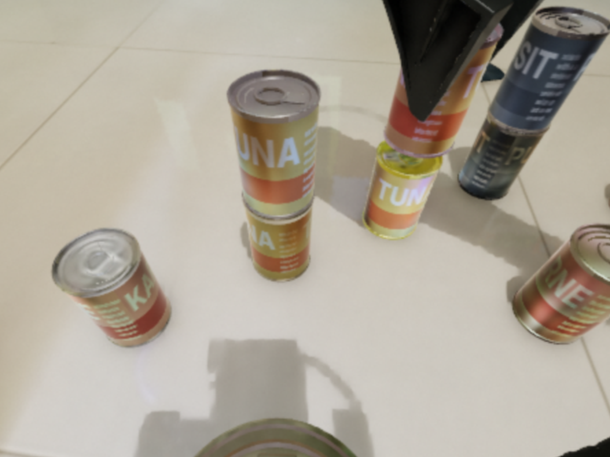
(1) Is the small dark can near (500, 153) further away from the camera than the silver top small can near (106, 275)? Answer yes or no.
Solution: Yes.
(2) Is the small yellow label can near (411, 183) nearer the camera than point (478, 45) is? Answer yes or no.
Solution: No.
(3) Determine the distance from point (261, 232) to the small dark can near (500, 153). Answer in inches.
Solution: 9.5 inches.
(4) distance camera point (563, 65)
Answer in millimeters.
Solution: 283 millimeters.
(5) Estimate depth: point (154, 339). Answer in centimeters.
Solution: 26.5 centimeters.
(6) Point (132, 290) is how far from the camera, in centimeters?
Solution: 22.1 centimeters.
